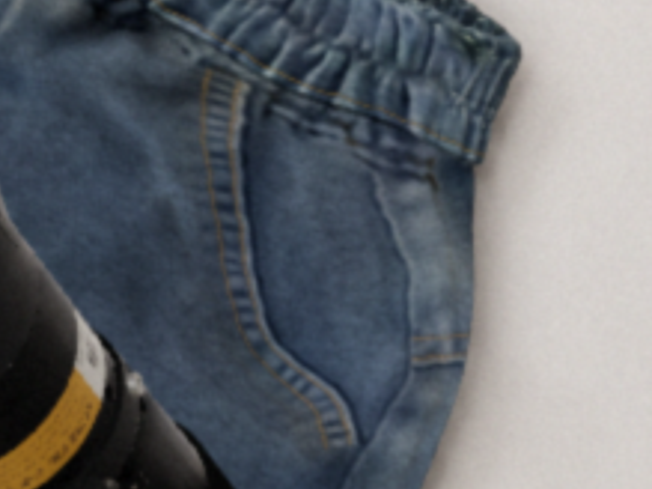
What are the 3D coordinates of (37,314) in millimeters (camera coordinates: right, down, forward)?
(-62, 15, 833)

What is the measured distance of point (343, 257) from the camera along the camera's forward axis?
3.362 feet

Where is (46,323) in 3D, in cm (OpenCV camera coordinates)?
(-6.0, 1.7, 83.6)

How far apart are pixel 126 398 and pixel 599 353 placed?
0.680ft

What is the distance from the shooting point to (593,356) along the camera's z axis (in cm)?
103.7

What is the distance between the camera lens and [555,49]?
41.67 inches

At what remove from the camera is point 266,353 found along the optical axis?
102.6cm

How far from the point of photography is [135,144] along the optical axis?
1028 mm

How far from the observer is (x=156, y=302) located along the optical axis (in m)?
1.03

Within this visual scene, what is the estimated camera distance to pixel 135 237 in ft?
3.37

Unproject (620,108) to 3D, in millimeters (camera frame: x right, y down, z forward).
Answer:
(80, -37, 1054)

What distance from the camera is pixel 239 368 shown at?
102.3 cm

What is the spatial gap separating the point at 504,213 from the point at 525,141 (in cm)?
2.1

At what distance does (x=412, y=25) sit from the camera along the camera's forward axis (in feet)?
3.37
